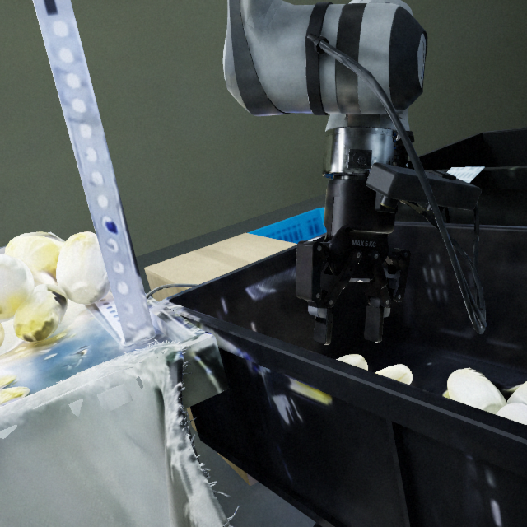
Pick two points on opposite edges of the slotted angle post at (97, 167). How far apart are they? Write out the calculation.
Physical span ≈ 3.4 cm
Edges: (79, 173), (111, 164)
Apparent span = √((111 - 79)² + (173 - 164)²) = 33 px
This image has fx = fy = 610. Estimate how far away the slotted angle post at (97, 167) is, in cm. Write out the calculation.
Distance from the camera = focal length · physical span / apparent span = 610 · 3.4 / 33 = 62.8 cm
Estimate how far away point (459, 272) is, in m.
0.447
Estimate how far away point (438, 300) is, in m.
0.918
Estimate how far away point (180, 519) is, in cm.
53.3
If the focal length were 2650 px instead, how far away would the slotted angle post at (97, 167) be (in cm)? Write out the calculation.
Distance from the camera = focal length · physical span / apparent span = 2650 · 3.4 / 33 = 273.0 cm
